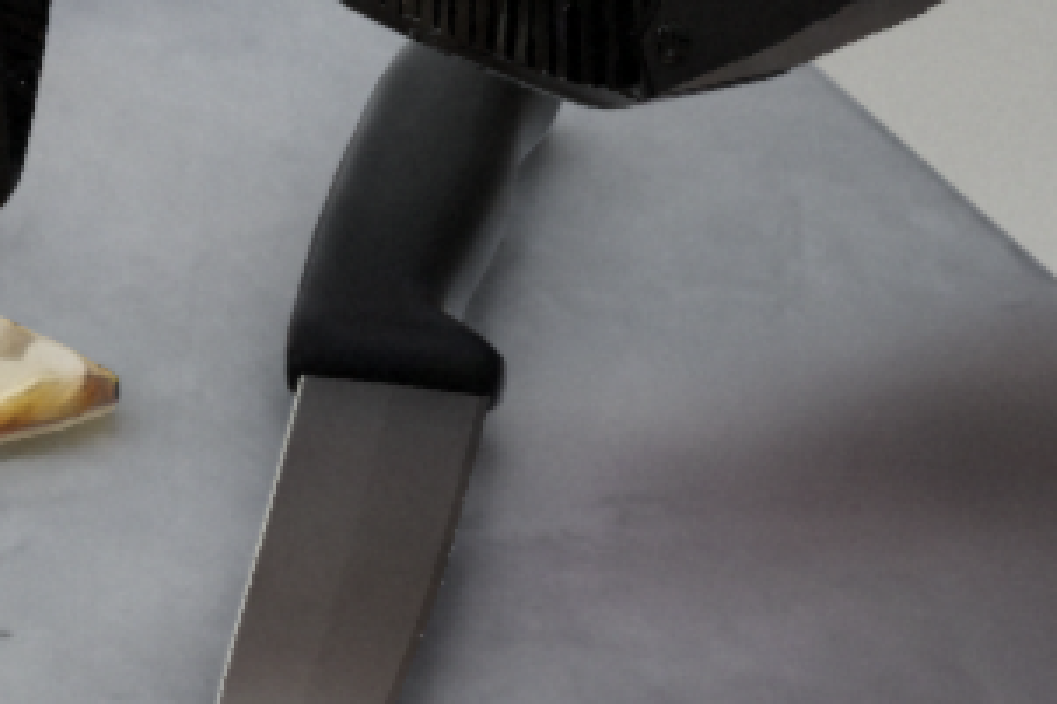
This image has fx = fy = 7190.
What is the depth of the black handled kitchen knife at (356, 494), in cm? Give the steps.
Real size ~ 2.6 cm
Endpoints: (276, 479), (461, 515)
Size in pixels = sqrt((461 - 276)**2 + (515 - 479)**2) = 188 px
Depth = focal length * real size / size in pixels = 7190 * 2.6 / 188 = 99.4 cm
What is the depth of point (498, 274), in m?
1.07
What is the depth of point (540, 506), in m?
1.00
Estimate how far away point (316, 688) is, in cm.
92.6
